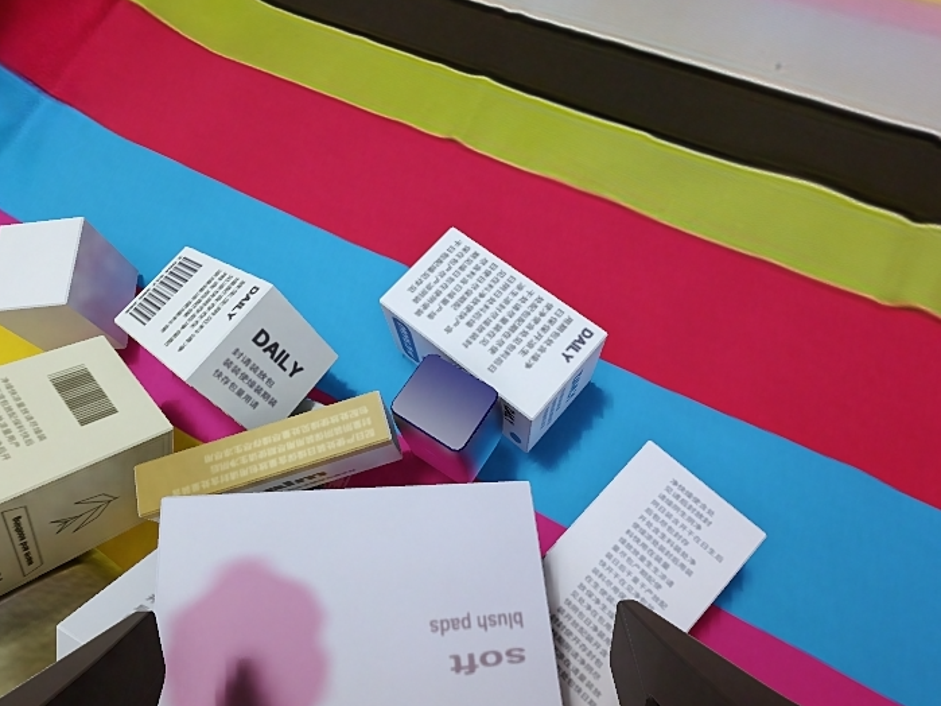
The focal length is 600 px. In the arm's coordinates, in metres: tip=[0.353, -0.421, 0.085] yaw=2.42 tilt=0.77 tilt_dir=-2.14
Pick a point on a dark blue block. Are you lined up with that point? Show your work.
Dark blue block: pixel (451, 399)
Going straight down, the gripper lands at: (414, 631)
Offset right in the image ~ 0.009 m
Offset up in the image ~ 0.065 m
Image right, in the arm's axes = (cos(yaw), sin(yaw)) = (cos(2.42), sin(2.42)) = (-0.751, 0.661)
Image up, in the arm's axes = (-sin(yaw), cos(yaw)) = (-0.661, -0.751)
Move = offset right * image right + offset up * image up = 0.009 * (-0.751, 0.661) + 0.065 * (-0.661, -0.751) = (-0.050, -0.043) m
Goal = tip + move = (0.353, -0.421) + (-0.050, -0.043) = (0.303, -0.464) m
Length of the move = sqrt((-0.050)**2 + (-0.043)**2) = 0.066 m
Lined up (within 0.02 m)? 0.066 >= 0.02, so no
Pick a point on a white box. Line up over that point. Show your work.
White box: pixel (226, 345)
Going straight down, the gripper lands at: (414, 631)
Offset right in the image ~ -0.058 m
Offset up in the image ~ 0.083 m
Image right, in the arm's axes = (cos(yaw), sin(yaw)) = (cos(2.42), sin(2.42)) = (-0.751, 0.661)
Image up, in the arm's axes = (-sin(yaw), cos(yaw)) = (-0.661, -0.751)
Move = offset right * image right + offset up * image up = -0.058 * (-0.751, 0.661) + 0.083 * (-0.661, -0.751) = (-0.011, -0.101) m
Goal = tip + move = (0.353, -0.421) + (-0.011, -0.101) = (0.342, -0.522) m
Length of the move = sqrt((-0.011)**2 + (-0.101)**2) = 0.102 m
Lined up before the move (within 0.02 m)? 0.102 >= 0.02, so no
